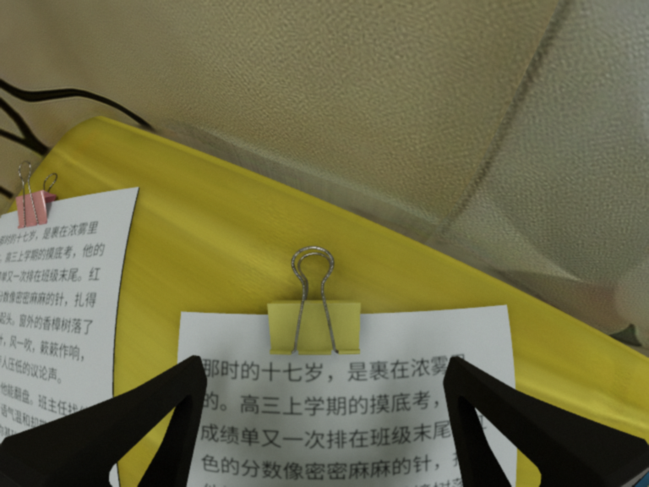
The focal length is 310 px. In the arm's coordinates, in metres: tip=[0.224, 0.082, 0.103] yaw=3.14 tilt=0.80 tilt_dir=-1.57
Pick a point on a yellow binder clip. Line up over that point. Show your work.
Yellow binder clip: at (297, 320)
Going straight down, the gripper lands at: (325, 375)
Error right in the picture ≈ -0.015 m
Error up in the picture ≈ 0.029 m
Picture right, in the arm's axes = (cos(yaw), sin(yaw)) = (cos(3.14), sin(3.14)) = (-1.000, 0.002)
Picture up, in the arm's axes = (-sin(yaw), cos(yaw)) = (-0.002, -1.000)
Move = error right × picture right + error up × picture up = -0.015 × (-1.000, 0.002) + 0.029 × (-0.002, -1.000) = (0.015, -0.029) m
Target = tip + move = (0.224, 0.082) + (0.015, -0.029) = (0.239, 0.053) m
Distance to move = √(0.015² + (-0.029)²) = 0.033 m
Already lined up (within 0.02 m)? 0.033 ≥ 0.02, so no
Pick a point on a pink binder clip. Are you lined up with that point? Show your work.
Pink binder clip: at (26, 210)
Going straight down, the gripper lands at: (325, 375)
Error right in the picture ≈ -0.283 m
Error up in the picture ≈ 0.109 m
Picture right, in the arm's axes = (cos(yaw), sin(yaw)) = (cos(3.14), sin(3.14)) = (-1.000, 0.002)
Picture up, in the arm's axes = (-sin(yaw), cos(yaw)) = (-0.002, -1.000)
Move = error right × picture right + error up × picture up = -0.283 × (-1.000, 0.002) + 0.109 × (-0.002, -1.000) = (0.283, -0.110) m
Target = tip + move = (0.224, 0.082) + (0.283, -0.110) = (0.507, -0.028) m
Distance to move = √(0.283² + (-0.110)²) = 0.304 m
Lined up (within 0.02 m)? 0.304 ≥ 0.02, so no
